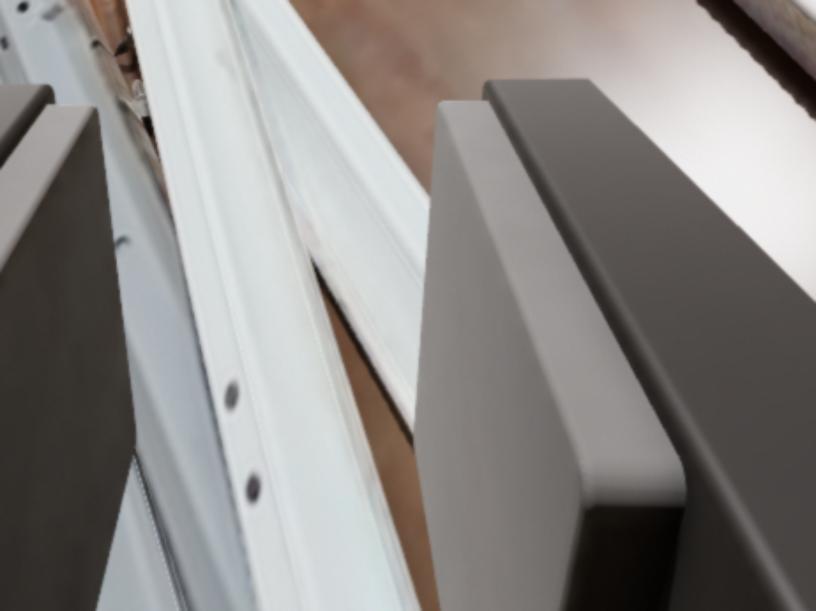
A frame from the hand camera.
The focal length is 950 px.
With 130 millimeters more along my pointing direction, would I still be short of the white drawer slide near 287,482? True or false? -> False
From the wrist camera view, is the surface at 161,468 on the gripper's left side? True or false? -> True
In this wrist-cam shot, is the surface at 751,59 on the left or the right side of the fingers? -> right
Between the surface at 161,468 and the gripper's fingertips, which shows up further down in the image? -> The surface at 161,468
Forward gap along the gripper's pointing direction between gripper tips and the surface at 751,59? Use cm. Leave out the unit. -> 12.0
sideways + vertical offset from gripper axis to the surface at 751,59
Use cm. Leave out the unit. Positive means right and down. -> 8.6, 1.7
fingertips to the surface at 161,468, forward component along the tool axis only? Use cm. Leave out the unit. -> 8.1
